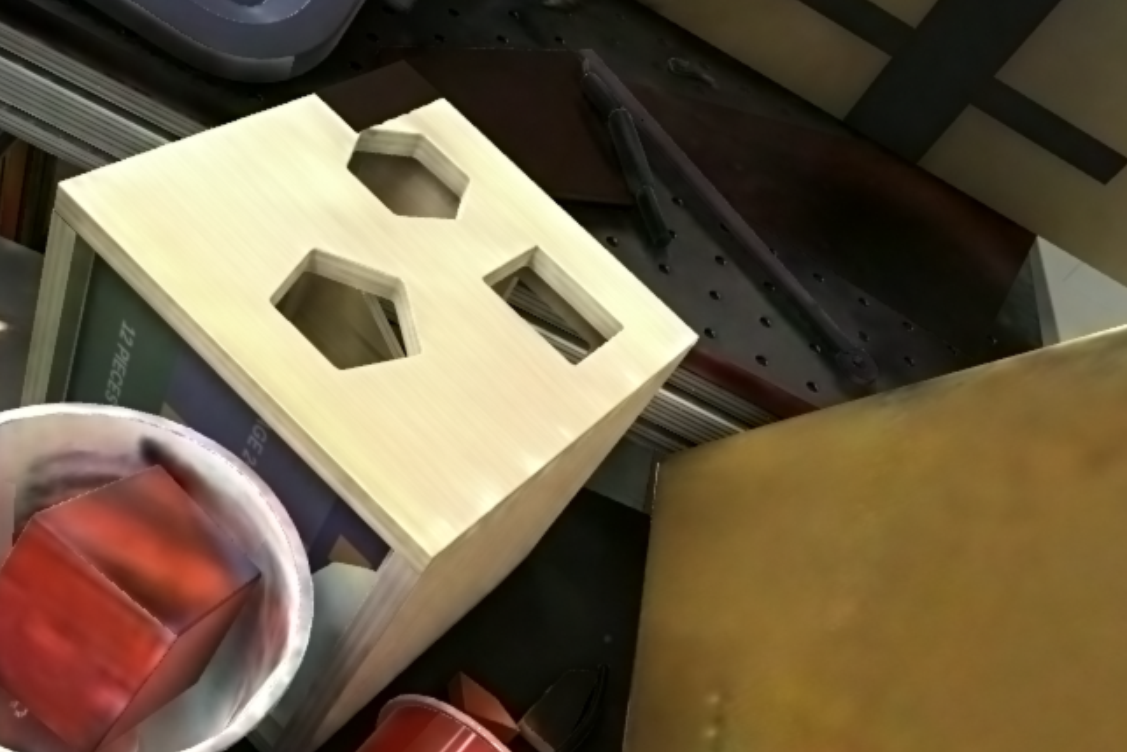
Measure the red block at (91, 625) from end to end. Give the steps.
Physical size ≈ 6.2 cm
Edge pixels: (24, 706), (194, 503)
Size in pixels = sqrt((194 - 24)^2 + (706 - 503)^2) = 265 px
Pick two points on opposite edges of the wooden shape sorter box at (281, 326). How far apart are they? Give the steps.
Physical size ≈ 18.2 cm
Edge pixels: (128, 157), (508, 576)
Size in pixels = sqrt((508 - 128)^2 + (576 - 157)^2) = 566 px
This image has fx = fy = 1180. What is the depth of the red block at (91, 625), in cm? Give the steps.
Depth = focal length * physical size / size in pixels = 1180 * 6.2 / 265 = 27.6 cm
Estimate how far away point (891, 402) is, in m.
0.462
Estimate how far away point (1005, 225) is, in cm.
66.3
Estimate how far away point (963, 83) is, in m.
0.615
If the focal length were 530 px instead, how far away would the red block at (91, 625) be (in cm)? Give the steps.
Depth = focal length * physical size / size in pixels = 530 * 6.2 / 265 = 12.4 cm
